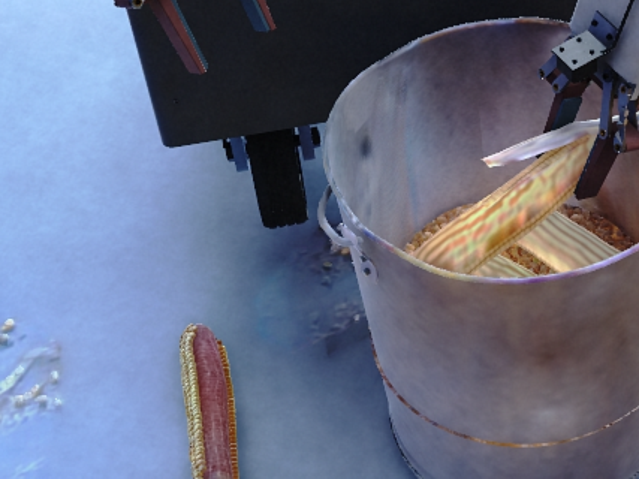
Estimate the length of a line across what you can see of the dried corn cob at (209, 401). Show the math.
Actual span ≈ 4.6 cm
Endpoints: (185, 404), (234, 399)
Span in pixels = √((234 - 185)² + (404 - 399)²) = 49 px
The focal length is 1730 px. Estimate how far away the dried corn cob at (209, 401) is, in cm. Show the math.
Distance = focal length · actual span / span in pixels = 1730 · 4.6 / 49 = 162.4 cm
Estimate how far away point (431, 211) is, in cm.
158.5
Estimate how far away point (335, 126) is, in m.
1.399
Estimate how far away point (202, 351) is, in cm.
163.3
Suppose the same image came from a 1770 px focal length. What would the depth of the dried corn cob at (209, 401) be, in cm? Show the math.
Distance = focal length · actual span / span in pixels = 1770 · 4.6 / 49 = 166.2 cm
